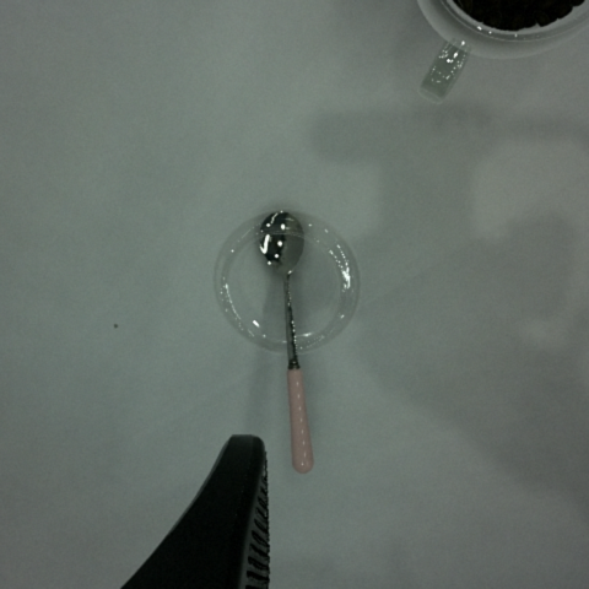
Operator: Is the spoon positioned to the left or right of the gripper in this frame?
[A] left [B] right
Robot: [A]
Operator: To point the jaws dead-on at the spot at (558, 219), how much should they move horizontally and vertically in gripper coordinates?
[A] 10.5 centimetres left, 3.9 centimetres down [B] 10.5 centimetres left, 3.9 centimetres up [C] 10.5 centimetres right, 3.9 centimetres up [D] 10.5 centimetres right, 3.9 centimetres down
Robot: [D]
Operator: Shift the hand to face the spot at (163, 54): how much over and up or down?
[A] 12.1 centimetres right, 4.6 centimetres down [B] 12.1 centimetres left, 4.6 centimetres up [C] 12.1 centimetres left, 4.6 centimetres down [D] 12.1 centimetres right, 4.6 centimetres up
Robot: [B]
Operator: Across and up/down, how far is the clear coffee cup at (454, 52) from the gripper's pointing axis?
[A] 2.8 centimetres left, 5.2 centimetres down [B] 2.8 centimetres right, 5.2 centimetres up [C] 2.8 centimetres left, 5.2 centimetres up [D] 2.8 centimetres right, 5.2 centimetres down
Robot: [B]
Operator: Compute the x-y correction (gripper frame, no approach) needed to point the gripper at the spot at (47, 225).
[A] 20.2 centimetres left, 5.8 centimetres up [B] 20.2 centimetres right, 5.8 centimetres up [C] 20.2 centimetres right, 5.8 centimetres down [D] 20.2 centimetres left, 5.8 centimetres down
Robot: [D]
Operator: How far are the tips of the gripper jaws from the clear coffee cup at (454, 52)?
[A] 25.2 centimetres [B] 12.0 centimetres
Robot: [A]
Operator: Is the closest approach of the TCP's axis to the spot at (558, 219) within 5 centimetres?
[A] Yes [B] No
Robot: [B]
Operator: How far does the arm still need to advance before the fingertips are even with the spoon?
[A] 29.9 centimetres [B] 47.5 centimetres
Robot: [A]
